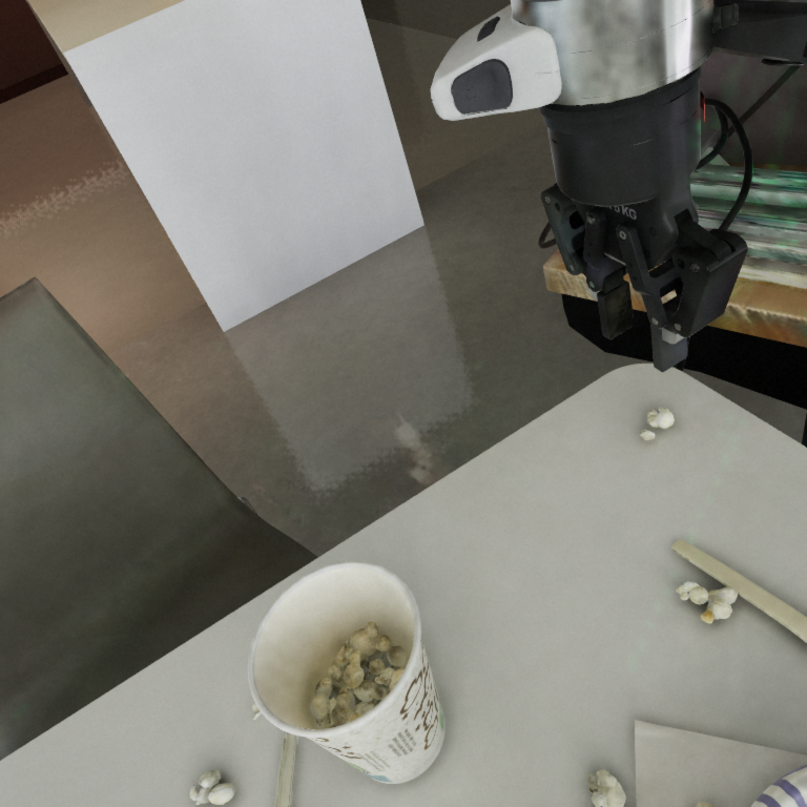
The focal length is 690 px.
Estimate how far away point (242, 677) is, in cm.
46.7
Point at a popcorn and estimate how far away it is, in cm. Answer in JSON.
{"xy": [365, 644], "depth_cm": 38.6}
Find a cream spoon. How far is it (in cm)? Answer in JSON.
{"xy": [797, 624], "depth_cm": 38.1}
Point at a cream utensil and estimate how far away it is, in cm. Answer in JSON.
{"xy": [281, 799], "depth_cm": 39.9}
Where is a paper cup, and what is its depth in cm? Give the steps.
Pixel: (406, 727)
Endpoints: (315, 569), (363, 773)
Size in pixels = sqrt((363 - 315)^2 + (773 - 569)^2) = 210 px
Physical size: about 11.0 cm
Distance = focal length * physical size / size in pixels = 690 * 11.0 / 210 = 36.1 cm
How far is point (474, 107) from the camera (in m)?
0.338
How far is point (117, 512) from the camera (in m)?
0.942
